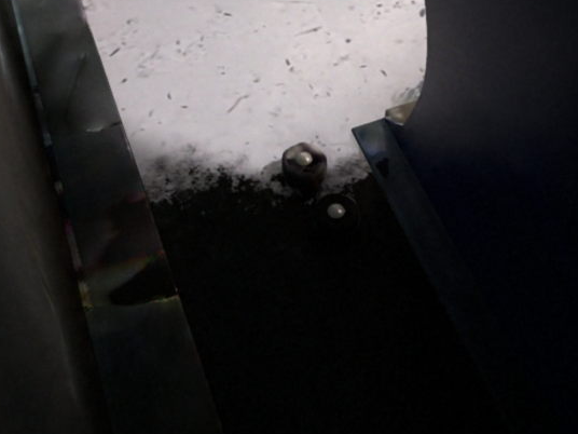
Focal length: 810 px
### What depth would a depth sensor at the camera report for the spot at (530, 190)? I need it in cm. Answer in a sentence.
Seen from the camera, the spot at (530, 190) lies at a depth of 21.8 centimeters.

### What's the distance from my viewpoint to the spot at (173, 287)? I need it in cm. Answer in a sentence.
The spot at (173, 287) lies at roughly 28.6 centimeters from the camera.

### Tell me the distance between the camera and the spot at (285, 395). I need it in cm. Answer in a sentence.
The camera is separated from the spot at (285, 395) by 26.4 centimeters.

